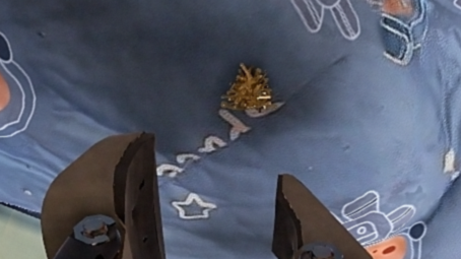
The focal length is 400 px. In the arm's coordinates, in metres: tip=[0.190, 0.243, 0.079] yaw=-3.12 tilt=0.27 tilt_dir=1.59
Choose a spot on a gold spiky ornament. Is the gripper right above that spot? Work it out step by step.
Gold spiky ornament: pixel (251, 85)
Where the gripper would land: (224, 107)
Gap right in the picture ≈ 0.010 m
Gap up in the picture ≈ 0.016 m
Picture right, in the arm's axes = (cos(yaw), sin(yaw)) = (cos(-3.12), sin(-3.12)) = (-1.000, -0.022)
Picture up, in the arm's axes = (-sin(yaw), cos(yaw)) = (0.022, -1.000)
Move = gap right × picture right + gap up × picture up = 0.010 × (-1.000, -0.022) + 0.016 × (0.022, -1.000) = (-0.010, -0.016) m
New position = tip + move = (0.190, 0.243) + (-0.010, -0.016) = (0.180, 0.227) m
Distance to move = √((-0.010)² + (-0.016)²) = 0.019 m
Lined up (within 0.02 m)? 0.019 < 0.02, so yes
